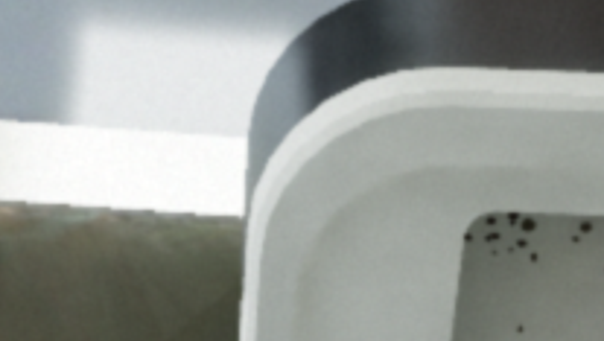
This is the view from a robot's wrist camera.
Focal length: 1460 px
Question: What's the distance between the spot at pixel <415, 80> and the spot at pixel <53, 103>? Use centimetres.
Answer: About 17.6 cm.

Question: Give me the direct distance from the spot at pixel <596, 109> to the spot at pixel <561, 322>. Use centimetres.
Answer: About 6.5 cm.

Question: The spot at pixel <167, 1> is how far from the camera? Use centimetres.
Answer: About 35.9 cm.

